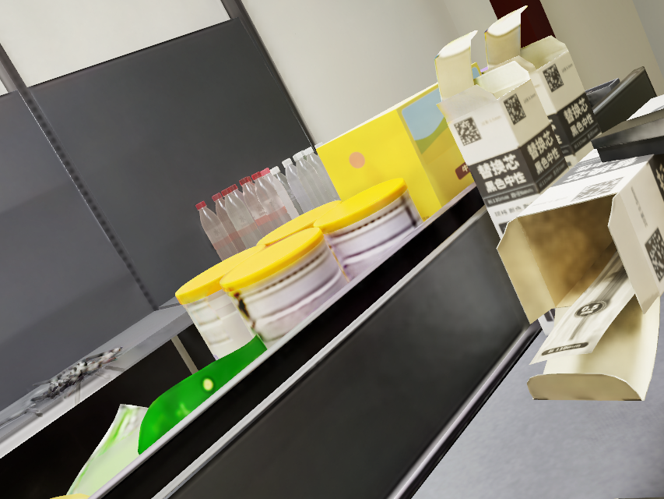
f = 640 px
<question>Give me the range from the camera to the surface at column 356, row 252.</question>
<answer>Around 582 mm.</answer>
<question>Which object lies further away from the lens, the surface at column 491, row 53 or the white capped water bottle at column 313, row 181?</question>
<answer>The white capped water bottle at column 313, row 181 is farther.</answer>
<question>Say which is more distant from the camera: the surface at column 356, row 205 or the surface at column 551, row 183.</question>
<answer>The surface at column 356, row 205 is farther.</answer>
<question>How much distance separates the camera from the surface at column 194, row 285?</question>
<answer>637 mm, roughly.</answer>
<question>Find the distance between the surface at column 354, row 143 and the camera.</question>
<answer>660 mm or so.</answer>
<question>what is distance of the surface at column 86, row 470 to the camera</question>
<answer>It's 676 mm away.</answer>
